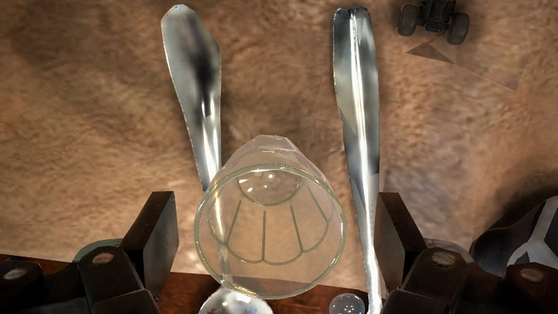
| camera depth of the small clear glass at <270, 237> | 0.197m |
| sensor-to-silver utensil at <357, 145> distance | 0.212m |
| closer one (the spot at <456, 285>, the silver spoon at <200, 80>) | the spot at <456, 285> |
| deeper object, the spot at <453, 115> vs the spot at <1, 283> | the spot at <453, 115> |
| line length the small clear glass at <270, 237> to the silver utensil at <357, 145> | 0.056m |
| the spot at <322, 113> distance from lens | 0.208m |
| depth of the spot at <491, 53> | 0.187m |
